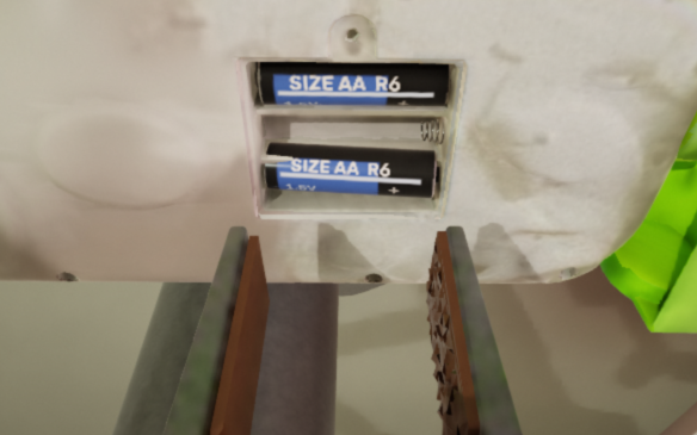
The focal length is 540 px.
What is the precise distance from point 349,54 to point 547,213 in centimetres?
7.5

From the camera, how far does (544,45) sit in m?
0.13

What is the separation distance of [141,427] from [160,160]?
25.0cm

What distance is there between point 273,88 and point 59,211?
7.6 centimetres

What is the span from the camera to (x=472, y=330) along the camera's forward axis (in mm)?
103

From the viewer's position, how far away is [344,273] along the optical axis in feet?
0.58

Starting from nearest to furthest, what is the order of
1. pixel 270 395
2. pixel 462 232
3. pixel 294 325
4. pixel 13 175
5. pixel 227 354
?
pixel 227 354
pixel 462 232
pixel 13 175
pixel 270 395
pixel 294 325

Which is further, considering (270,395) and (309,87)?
(270,395)

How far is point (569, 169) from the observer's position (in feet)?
0.49

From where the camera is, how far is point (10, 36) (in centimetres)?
12.7

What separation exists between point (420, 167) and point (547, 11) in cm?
5.0

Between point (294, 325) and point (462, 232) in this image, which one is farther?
point (294, 325)

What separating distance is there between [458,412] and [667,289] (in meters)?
0.12

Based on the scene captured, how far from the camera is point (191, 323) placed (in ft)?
1.26

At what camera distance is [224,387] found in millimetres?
96

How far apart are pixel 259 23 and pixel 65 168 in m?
0.07

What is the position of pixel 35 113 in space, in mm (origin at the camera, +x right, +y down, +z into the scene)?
(-80, -27, 140)

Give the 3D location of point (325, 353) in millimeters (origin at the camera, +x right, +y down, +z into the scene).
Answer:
(-18, 103, 413)

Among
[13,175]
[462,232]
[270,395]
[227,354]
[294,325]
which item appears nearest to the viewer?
[227,354]

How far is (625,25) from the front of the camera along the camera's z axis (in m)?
0.12

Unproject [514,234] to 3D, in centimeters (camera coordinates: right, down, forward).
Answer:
(5.1, 0.5, 16.6)

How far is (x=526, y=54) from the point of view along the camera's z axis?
129 mm

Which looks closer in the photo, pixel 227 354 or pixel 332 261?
pixel 227 354
